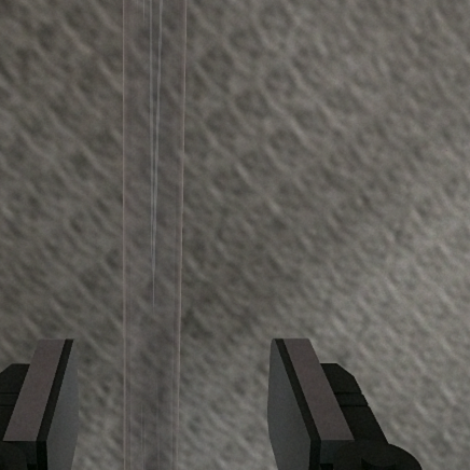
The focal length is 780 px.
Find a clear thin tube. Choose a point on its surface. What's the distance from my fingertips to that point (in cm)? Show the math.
Where the fingertips would meet: at (174, 395), depth ≈ 15.0 cm
Clear thin tube: at (143, 409), depth ≈ 17.9 cm
Ahead = object depth − fingertip depth = 17.9 − 15.0 = 2.9 cm
Right of the fingertips ≈ -0.6 cm
Down from the fingertips ≈ 1.0 cm
Distance = √(ahead² + right² + down²) = √(2.9² + (-0.6)² + 1.0²) = 3.1 cm
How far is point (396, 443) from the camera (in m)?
0.197
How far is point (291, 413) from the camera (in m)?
0.131
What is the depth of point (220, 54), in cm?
17.0
